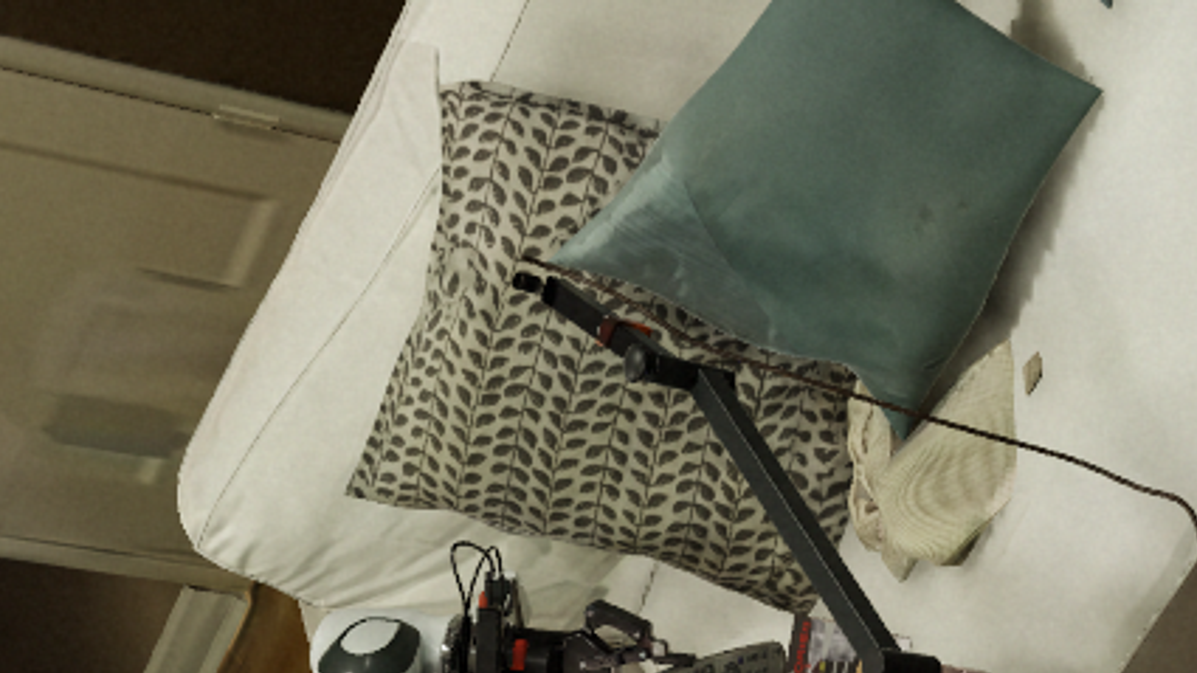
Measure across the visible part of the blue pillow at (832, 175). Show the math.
Physical span ~ 31.1 cm
Edge pixels: (690, 96), (999, 268)
Span in the image = sqrt((999 - 690)**2 + (268 - 96)**2) = 354 px
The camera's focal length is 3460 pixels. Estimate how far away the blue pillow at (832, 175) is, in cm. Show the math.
Depth = focal length * physical span / span in the image = 3460 * 31.1 / 354 = 304.0 cm
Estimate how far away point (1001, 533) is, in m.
3.043
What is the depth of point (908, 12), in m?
2.990
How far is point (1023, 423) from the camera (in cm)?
303.9
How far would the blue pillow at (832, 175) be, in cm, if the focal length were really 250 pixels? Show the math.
Depth = focal length * physical span / span in the image = 250 * 31.1 / 354 = 22.0 cm
